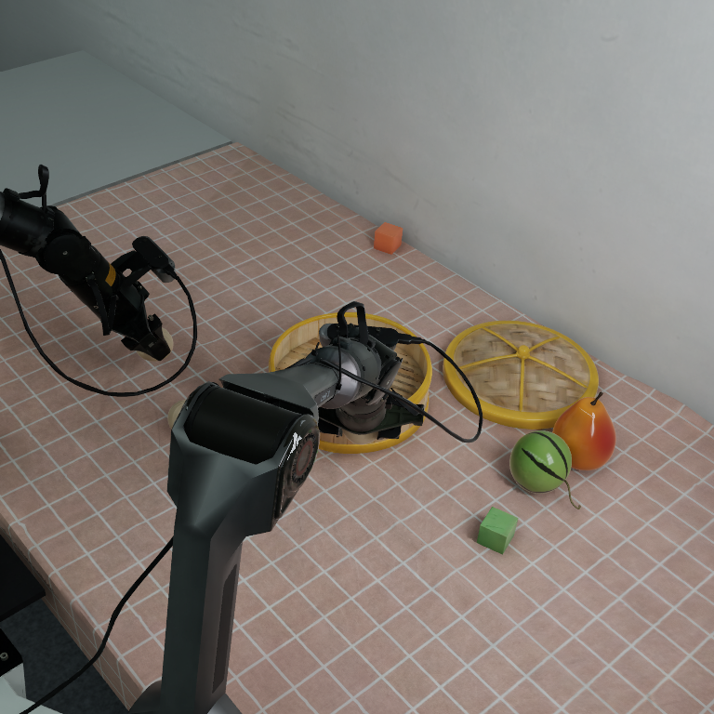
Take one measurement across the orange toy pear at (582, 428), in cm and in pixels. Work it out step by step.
Real size ~ 8.8 cm
Endpoints: (574, 403), (597, 468)
Size in the image = sqrt((597 - 574)**2 + (468 - 403)**2) = 69 px
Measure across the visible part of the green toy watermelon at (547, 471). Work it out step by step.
Real size ~ 7.1 cm
Endpoints: (513, 478), (570, 467)
Size in the image = sqrt((570 - 513)**2 + (478 - 467)**2) = 58 px
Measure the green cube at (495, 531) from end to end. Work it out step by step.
Real size ~ 4.7 cm
Endpoints: (488, 548), (505, 512)
Size in the image = sqrt((505 - 488)**2 + (548 - 512)**2) = 40 px
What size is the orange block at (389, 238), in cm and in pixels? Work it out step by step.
Real size ~ 5.0 cm
Endpoints: (374, 233), (401, 242)
Size in the image = sqrt((401 - 374)**2 + (242 - 233)**2) = 28 px
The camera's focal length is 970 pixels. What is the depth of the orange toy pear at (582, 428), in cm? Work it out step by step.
Distance = focal length * real size / size in the image = 970 * 8.8 / 69 = 123.7 cm
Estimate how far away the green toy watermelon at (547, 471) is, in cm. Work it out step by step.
Distance = focal length * real size / size in the image = 970 * 7.1 / 58 = 118.7 cm
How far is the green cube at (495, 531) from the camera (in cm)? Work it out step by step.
Distance = focal length * real size / size in the image = 970 * 4.7 / 40 = 114.0 cm
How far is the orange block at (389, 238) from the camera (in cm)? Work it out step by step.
Distance = focal length * real size / size in the image = 970 * 5.0 / 28 = 173.2 cm
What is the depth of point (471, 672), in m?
1.020
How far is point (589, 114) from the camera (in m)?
1.280
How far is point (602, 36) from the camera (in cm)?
121.7
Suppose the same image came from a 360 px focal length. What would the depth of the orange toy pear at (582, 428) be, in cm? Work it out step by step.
Distance = focal length * real size / size in the image = 360 * 8.8 / 69 = 45.9 cm
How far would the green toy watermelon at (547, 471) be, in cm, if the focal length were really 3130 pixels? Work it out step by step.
Distance = focal length * real size / size in the image = 3130 * 7.1 / 58 = 383.2 cm
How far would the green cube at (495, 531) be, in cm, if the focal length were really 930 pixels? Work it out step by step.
Distance = focal length * real size / size in the image = 930 * 4.7 / 40 = 109.3 cm
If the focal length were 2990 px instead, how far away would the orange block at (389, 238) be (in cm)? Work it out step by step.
Distance = focal length * real size / size in the image = 2990 * 5.0 / 28 = 533.9 cm
